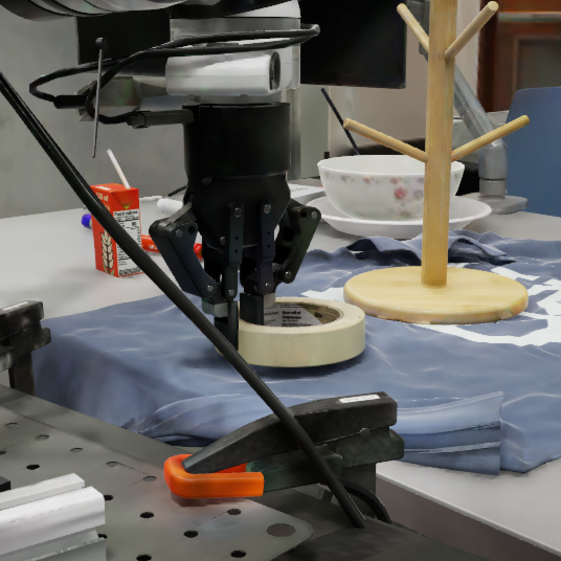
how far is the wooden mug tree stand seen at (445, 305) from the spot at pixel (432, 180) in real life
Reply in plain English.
Somewhere around 11.2 centimetres.
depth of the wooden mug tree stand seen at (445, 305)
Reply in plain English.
Around 87.7 centimetres.
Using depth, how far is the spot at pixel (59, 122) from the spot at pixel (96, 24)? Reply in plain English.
About 34.4 centimetres apart.
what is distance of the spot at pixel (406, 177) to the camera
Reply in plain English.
118.7 centimetres.
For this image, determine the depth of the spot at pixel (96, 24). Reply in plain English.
Its depth is about 171.1 centimetres.
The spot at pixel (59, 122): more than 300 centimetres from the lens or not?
no
